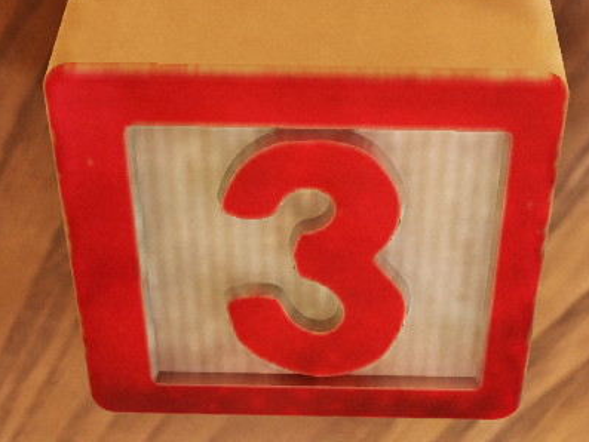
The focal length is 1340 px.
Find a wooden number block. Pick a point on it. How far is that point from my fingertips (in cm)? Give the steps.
Where the fingertips would meet: pixel (263, 169), depth ≈ 9.4 cm
Wooden number block: pixel (380, 150), depth ≈ 7.7 cm
Forward = object depth − fingertip depth = 7.7 − 9.4 = -1.7 cm
Right of the fingertips ≈ 0.8 cm
Down from the fingertips ≈ -0.2 cm
Distance = √(forward² + right² + down²) = √((-1.7)² + 0.8² + (-0.2)²) = 1.9 cm
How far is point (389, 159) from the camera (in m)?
0.08
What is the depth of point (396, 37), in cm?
7.5
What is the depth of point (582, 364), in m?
0.13
